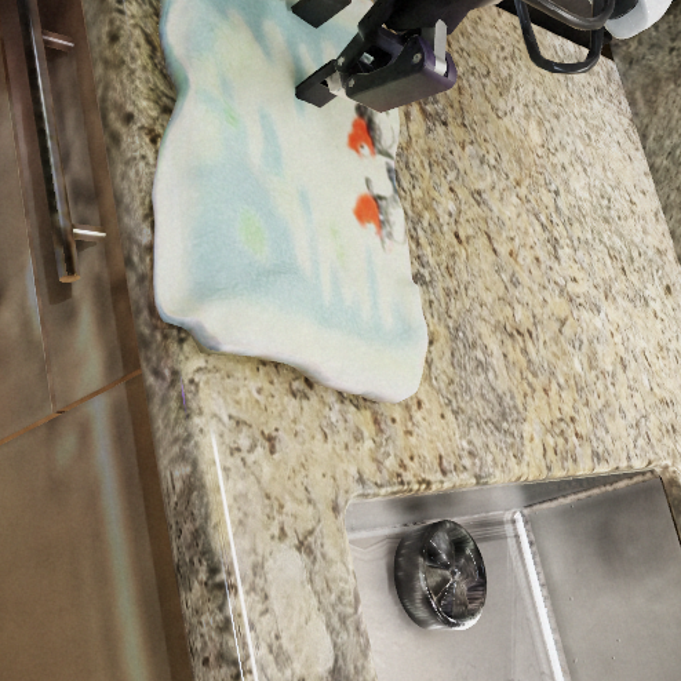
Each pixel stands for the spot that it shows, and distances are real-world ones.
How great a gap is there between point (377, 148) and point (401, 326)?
0.124 meters

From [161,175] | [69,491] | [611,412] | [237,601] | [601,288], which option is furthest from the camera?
[601,288]

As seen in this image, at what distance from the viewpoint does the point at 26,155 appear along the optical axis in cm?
66.9

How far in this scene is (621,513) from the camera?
0.873 m

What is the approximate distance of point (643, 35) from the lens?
1008mm

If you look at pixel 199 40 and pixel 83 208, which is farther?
pixel 83 208

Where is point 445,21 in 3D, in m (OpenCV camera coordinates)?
(0.056, -0.170, 0.558)

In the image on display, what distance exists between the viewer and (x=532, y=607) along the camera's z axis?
0.909 metres

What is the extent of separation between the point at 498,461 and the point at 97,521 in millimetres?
250

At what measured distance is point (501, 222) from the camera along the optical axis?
30.22 inches

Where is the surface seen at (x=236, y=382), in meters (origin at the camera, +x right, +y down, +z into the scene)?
(-0.052, 0.021, 0.526)

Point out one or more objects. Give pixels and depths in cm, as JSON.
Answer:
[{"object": "sink drain stopper", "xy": [432, 549], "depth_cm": 80.3}]

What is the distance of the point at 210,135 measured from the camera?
0.545 m

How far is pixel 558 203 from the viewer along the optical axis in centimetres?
84.3

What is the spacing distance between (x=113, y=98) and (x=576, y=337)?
0.402 m

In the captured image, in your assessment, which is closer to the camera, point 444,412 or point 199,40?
point 199,40

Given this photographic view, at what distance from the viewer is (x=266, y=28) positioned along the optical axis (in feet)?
2.014

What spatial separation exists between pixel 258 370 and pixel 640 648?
0.483 metres
